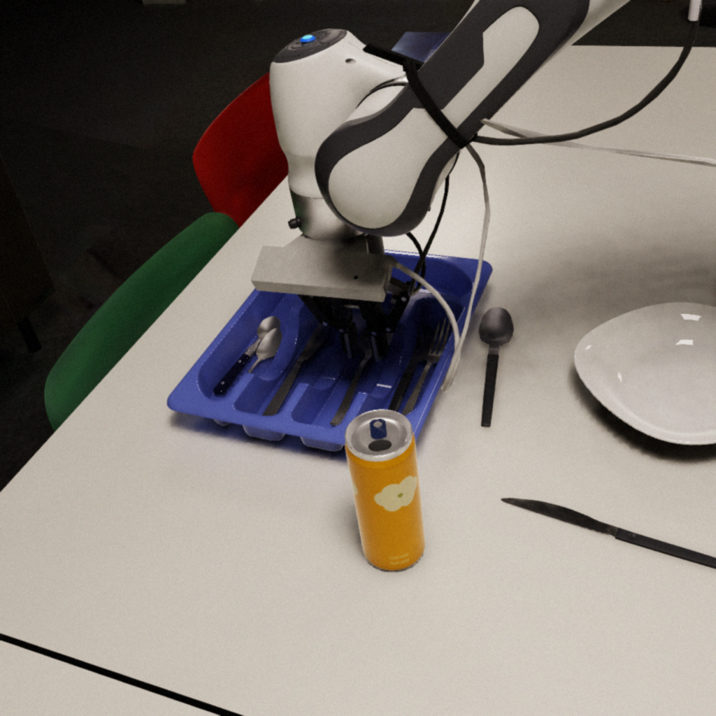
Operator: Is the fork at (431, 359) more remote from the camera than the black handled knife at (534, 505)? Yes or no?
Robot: yes
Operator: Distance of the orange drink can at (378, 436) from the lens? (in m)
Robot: 0.670 m
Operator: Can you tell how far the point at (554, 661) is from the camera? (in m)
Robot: 0.656 m
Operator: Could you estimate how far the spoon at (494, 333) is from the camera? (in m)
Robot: 0.987 m
